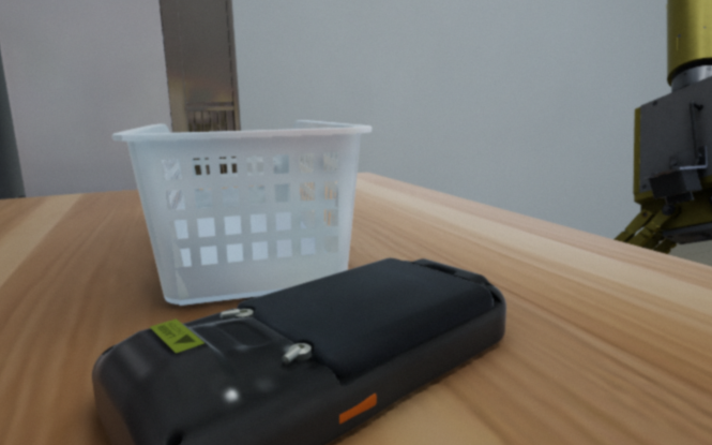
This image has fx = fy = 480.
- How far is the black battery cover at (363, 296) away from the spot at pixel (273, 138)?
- Around 0.090 m.
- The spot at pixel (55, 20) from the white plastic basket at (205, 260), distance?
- Around 0.529 m.
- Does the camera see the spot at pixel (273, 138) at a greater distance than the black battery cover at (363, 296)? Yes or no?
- Yes.
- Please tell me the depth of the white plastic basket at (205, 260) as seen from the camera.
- Around 0.309 m.
